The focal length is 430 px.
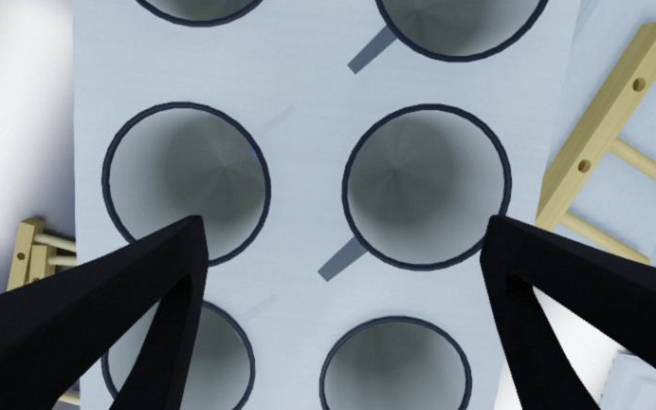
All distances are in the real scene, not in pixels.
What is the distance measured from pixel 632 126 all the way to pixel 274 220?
264 millimetres

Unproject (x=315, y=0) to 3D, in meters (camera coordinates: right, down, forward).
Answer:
(-0.004, -0.058, 0.123)

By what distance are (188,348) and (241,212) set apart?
0.091 metres

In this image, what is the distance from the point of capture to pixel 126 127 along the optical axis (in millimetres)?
126

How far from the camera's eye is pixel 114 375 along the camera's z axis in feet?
0.482

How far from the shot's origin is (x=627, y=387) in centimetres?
47.3

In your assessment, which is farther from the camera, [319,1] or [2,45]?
[2,45]

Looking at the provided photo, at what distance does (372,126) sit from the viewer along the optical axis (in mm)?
128

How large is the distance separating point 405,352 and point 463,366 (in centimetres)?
4.8

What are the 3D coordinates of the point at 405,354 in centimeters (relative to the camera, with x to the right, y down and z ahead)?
(3.4, 6.7, 19.3)

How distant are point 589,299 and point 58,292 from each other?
7.6cm

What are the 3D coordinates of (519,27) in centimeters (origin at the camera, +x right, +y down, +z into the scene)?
(5.6, -5.2, 12.7)

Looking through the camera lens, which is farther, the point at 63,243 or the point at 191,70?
the point at 63,243

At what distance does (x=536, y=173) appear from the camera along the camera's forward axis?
135mm

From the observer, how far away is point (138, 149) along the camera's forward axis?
0.478 feet

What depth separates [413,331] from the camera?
0.639 feet

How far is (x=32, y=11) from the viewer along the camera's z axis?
396 mm

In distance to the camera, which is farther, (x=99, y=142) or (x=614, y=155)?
(x=614, y=155)

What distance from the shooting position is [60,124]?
418mm

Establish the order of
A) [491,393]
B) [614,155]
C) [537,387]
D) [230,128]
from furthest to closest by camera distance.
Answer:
[614,155] → [230,128] → [491,393] → [537,387]

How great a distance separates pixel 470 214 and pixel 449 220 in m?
0.011

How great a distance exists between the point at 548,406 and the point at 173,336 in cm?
7.3

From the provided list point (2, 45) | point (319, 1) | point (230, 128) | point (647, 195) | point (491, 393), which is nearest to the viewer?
point (319, 1)
